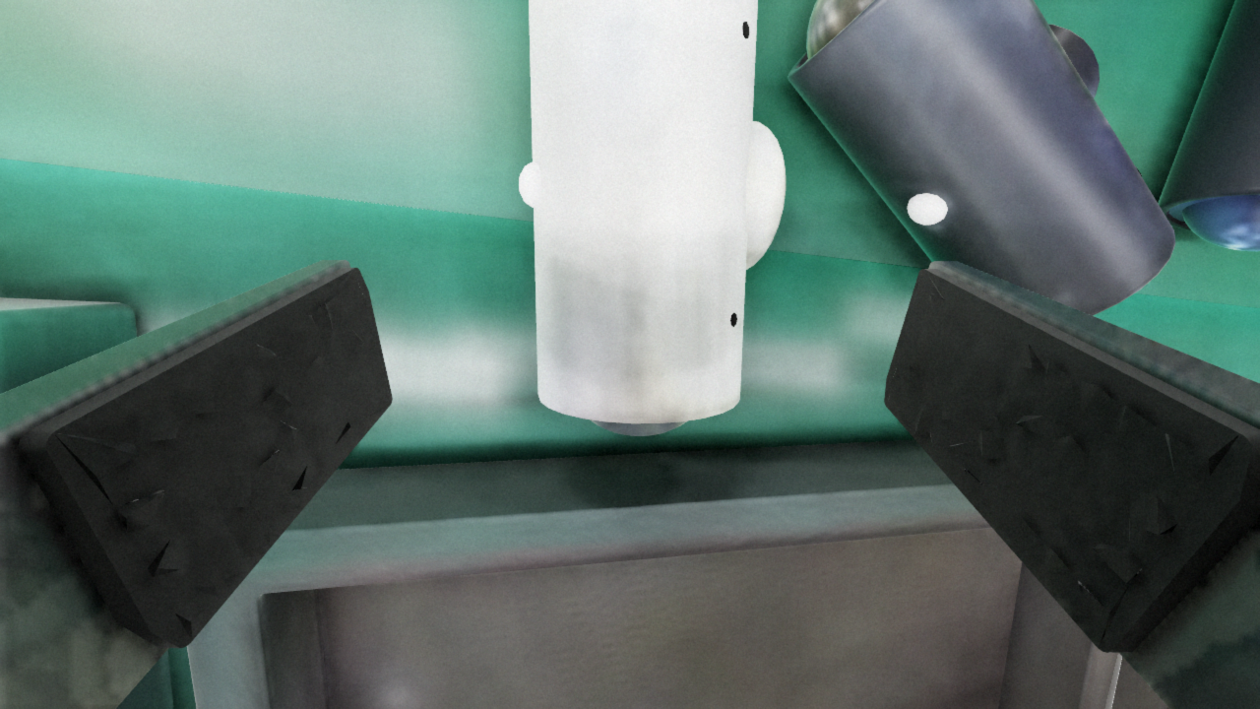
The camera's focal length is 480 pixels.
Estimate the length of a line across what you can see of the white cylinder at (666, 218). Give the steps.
Real size ≈ 5.8 cm
Edges: (533, 218), (780, 218)
Apparent size = 780 - 533 = 247 px
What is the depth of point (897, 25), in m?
0.11
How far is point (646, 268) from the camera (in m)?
0.10
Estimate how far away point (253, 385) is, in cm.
5.2
